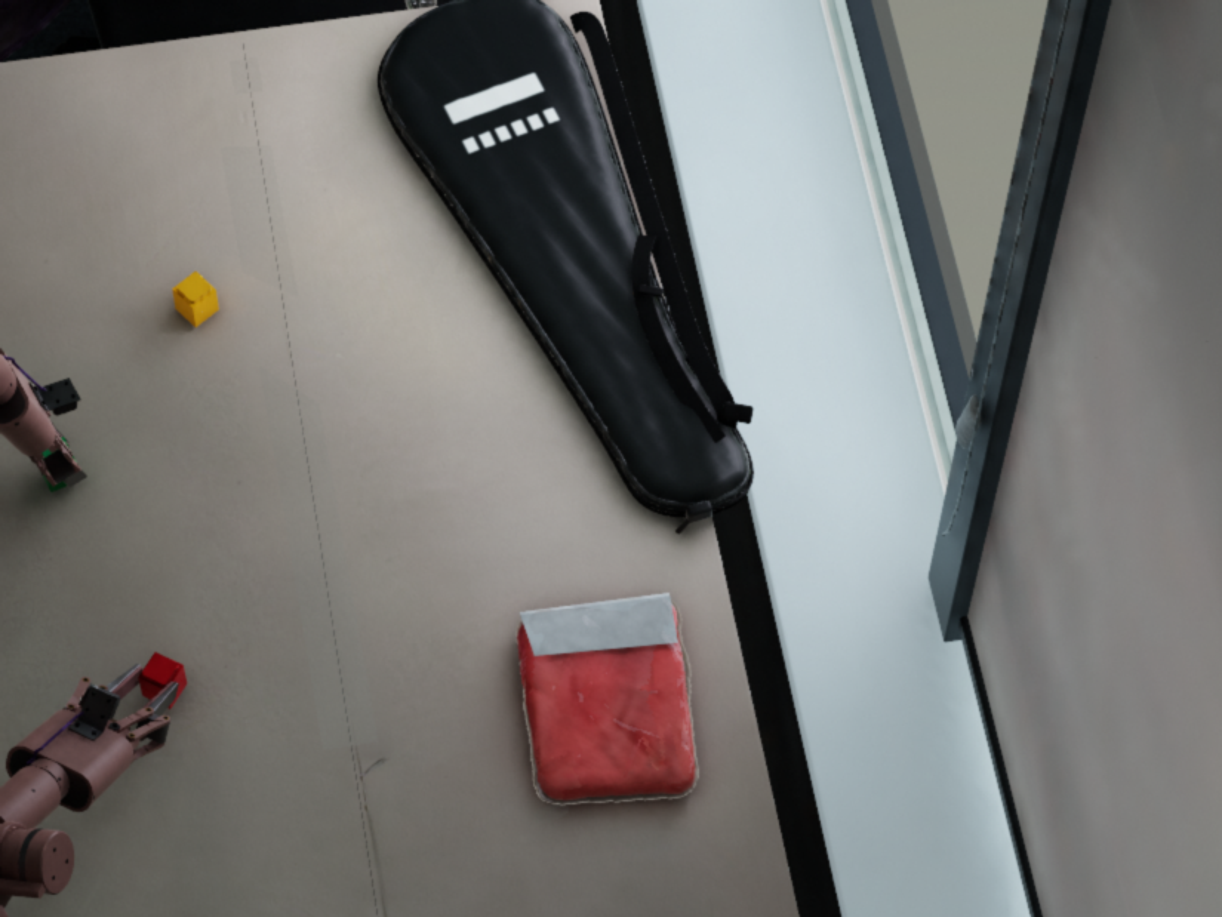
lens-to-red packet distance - 361 centimetres
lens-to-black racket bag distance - 379 centimetres
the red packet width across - 16 centimetres
